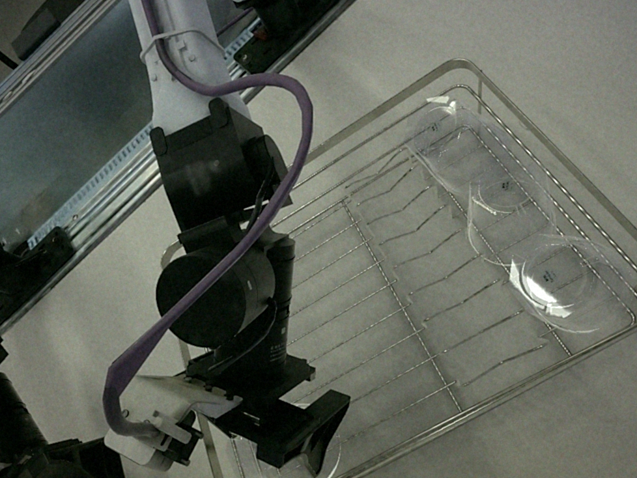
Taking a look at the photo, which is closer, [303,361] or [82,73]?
[303,361]

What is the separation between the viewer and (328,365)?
0.538 m

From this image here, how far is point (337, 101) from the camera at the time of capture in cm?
69.2

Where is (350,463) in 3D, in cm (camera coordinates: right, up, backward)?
(3.3, -22.9, -48.6)

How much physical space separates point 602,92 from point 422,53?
0.233 m

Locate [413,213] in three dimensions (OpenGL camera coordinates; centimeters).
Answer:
(11.3, 3.1, -57.2)

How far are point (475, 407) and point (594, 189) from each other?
20.6 centimetres

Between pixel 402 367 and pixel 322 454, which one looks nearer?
pixel 322 454

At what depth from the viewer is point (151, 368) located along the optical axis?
0.633 m

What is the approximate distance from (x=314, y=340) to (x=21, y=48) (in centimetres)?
107.3

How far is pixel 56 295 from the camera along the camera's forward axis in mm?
765

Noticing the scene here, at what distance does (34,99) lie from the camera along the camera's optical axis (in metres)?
1.068

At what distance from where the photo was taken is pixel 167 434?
0.920 feet

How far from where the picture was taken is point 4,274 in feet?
2.437

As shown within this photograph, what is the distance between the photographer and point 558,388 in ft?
1.449

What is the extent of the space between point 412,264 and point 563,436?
0.718 feet

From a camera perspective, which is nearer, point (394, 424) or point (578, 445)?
point (578, 445)
